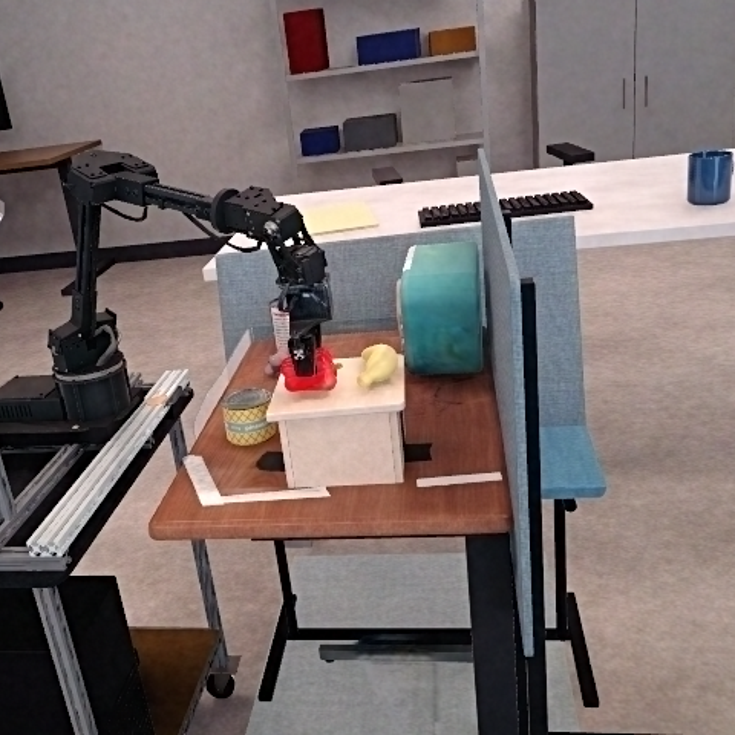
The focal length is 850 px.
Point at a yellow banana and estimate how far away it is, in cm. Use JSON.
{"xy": [382, 363], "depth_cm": 95.0}
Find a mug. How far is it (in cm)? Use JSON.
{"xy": [708, 190], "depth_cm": 166.4}
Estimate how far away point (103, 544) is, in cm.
217.3
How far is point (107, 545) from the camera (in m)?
2.163
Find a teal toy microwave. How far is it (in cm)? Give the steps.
Location: (435, 334)
Edges: (396, 310), (480, 306)
Span in the image = √((480 - 396)² + (310 - 306)²) = 84 px
Real span ≈ 12.4 cm
Depth = focal length · real span / span in the image = 850 · 12.4 / 84 = 125.5 cm
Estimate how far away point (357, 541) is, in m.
2.033
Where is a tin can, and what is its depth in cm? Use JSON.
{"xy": [242, 406], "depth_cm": 108.3}
